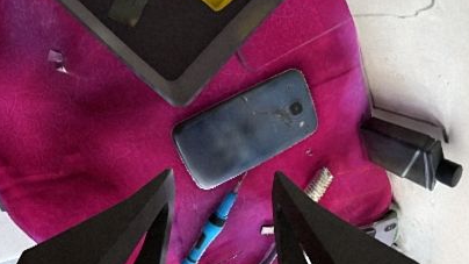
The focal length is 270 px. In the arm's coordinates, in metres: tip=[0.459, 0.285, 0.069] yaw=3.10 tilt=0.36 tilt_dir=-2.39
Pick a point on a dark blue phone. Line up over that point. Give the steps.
Dark blue phone: at (274, 114)
Where the gripper would land: (193, 121)
Error right in the picture ≈ 0.069 m
Error up in the picture ≈ 0.003 m
Picture right, in the arm's axes = (cos(yaw), sin(yaw)) = (cos(3.10), sin(3.10)) = (-0.999, 0.042)
Picture up, in the arm's axes = (-sin(yaw), cos(yaw)) = (-0.042, -0.999)
Move = error right · picture right + error up · picture up = 0.069 · (-0.999, 0.042) + 0.003 · (-0.042, -0.999) = (-0.069, 0.000) m
Goal = tip + move = (0.459, 0.285) + (-0.069, 0.000) = (0.390, 0.285) m
Distance to move = √((-0.069)² + 0.000²) = 0.069 m
Lined up to begin with (within 0.02 m)? 0.069 ≥ 0.02, so no
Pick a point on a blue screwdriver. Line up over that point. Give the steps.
Blue screwdriver: at (211, 225)
Where the gripper would land: (193, 121)
Error right in the picture ≈ 0.013 m
Error up in the picture ≈ -0.097 m
Picture right, in the arm's axes = (cos(yaw), sin(yaw)) = (cos(3.10), sin(3.10)) = (-0.999, 0.042)
Picture up, in the arm's axes = (-sin(yaw), cos(yaw)) = (-0.042, -0.999)
Move = error right · picture right + error up · picture up = 0.013 · (-0.999, 0.042) + (-0.097) · (-0.042, -0.999) = (-0.009, 0.097) m
Goal = tip + move = (0.459, 0.285) + (-0.009, 0.097) = (0.450, 0.382) m
Distance to move = √((-0.009)² + 0.097²) = 0.097 m
Lined up to begin with (within 0.02 m)? 0.097 ≥ 0.02, so no
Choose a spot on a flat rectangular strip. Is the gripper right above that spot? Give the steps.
Flat rectangular strip: at (132, 1)
Where the gripper would land: (193, 121)
Error right in the picture ≈ -0.047 m
Error up in the picture ≈ 0.091 m
Picture right, in the arm's axes = (cos(yaw), sin(yaw)) = (cos(3.10), sin(3.10)) = (-0.999, 0.042)
Picture up, in the arm's axes = (-sin(yaw), cos(yaw)) = (-0.042, -0.999)
Move = error right · picture right + error up · picture up = -0.047 · (-0.999, 0.042) + 0.091 · (-0.042, -0.999) = (0.043, -0.093) m
Goal = tip + move = (0.459, 0.285) + (0.043, -0.093) = (0.502, 0.192) m
Distance to move = √(0.043² + (-0.093)²) = 0.102 m
Lined up (within 0.02 m)? 0.102 ≥ 0.02, so no
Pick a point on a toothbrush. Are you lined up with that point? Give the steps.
Toothbrush: at (269, 257)
Where the gripper would land: (193, 121)
Error right in the picture ≈ 0.077 m
Error up in the picture ≈ -0.156 m
Picture right, in the arm's axes = (cos(yaw), sin(yaw)) = (cos(3.10), sin(3.10)) = (-0.999, 0.042)
Picture up, in the arm's axes = (-sin(yaw), cos(yaw)) = (-0.042, -0.999)
Move = error right · picture right + error up · picture up = 0.077 · (-0.999, 0.042) + (-0.156) · (-0.042, -0.999) = (-0.070, 0.159) m
Goal = tip + move = (0.459, 0.285) + (-0.070, 0.159) = (0.389, 0.444) m
Distance to move = √((-0.070)² + 0.159²) = 0.174 m
Lined up (within 0.02 m)? 0.174 ≥ 0.02, so no
